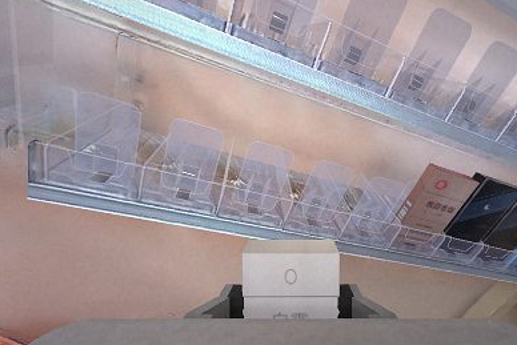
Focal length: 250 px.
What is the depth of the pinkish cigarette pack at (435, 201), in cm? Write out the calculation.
Actual size ≈ 7.1 cm
Opposite edges: (417, 229), (455, 171)
Apparent size = √((455 − 417)² + (229 − 171)²) = 69 px
Distance = focal length × actual size / apparent size = 250 × 7.1 / 69 = 25.7 cm
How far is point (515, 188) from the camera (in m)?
0.260
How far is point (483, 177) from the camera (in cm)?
25.2
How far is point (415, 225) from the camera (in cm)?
26.3
